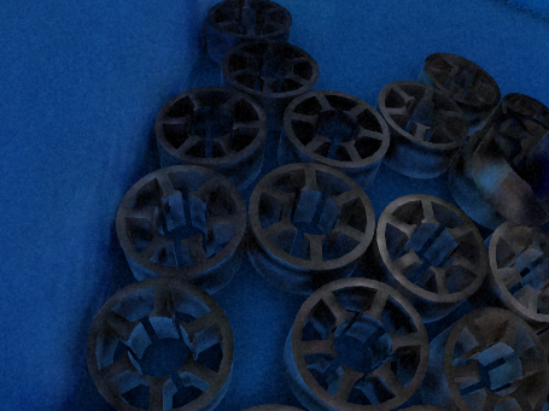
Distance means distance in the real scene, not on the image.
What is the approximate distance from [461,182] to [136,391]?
0.13 m

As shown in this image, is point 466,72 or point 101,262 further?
point 466,72

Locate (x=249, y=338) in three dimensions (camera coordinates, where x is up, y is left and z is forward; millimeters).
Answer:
(-36, 7, 117)

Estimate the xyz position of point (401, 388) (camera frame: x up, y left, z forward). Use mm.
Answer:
(-43, -31, 96)

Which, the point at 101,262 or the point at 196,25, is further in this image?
the point at 196,25

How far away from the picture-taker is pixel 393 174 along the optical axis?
15.6cm

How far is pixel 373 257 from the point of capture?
12.1 centimetres

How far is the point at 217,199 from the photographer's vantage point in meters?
0.13

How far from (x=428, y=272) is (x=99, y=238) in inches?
3.55

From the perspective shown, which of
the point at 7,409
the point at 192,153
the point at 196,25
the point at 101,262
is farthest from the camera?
the point at 196,25

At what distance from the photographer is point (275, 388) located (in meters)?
0.11

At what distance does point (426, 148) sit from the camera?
143mm

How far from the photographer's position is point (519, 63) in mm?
220

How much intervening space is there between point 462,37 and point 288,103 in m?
0.14

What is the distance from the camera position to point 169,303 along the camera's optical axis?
4.19 inches

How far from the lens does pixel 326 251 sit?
0.13m

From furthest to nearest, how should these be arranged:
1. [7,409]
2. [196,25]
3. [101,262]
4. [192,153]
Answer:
[196,25] → [192,153] → [101,262] → [7,409]

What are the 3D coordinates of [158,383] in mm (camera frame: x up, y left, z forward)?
(-40, 26, 91)

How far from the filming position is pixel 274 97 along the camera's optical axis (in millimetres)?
147

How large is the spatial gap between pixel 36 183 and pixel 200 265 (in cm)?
4.8

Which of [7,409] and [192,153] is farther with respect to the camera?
[192,153]

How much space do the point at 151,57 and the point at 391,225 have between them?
8.7cm

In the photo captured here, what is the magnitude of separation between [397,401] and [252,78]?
0.12 meters
